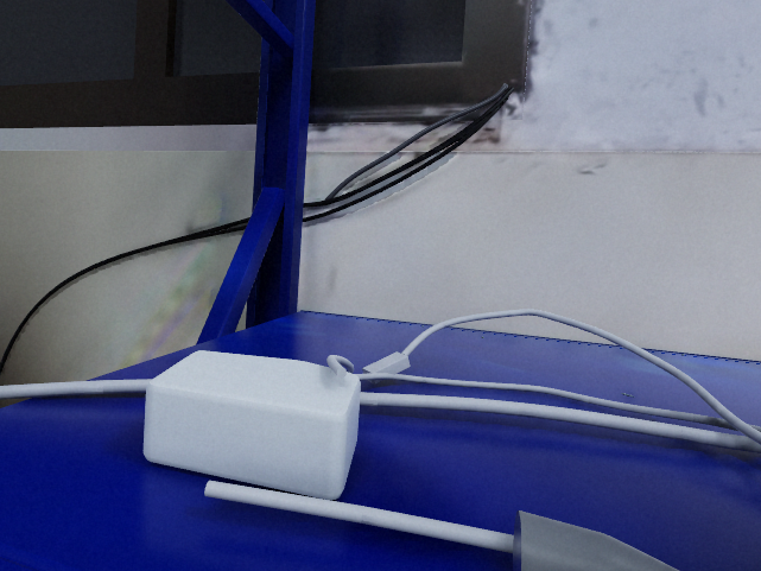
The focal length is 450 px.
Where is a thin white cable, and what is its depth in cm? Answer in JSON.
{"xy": [418, 379], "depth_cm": 25.9}
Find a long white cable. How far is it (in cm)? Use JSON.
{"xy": [736, 443], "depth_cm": 18.8}
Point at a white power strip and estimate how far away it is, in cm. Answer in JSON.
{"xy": [217, 417], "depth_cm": 14.3}
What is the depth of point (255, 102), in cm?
54.6
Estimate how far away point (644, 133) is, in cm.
42.8
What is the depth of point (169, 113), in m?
0.582
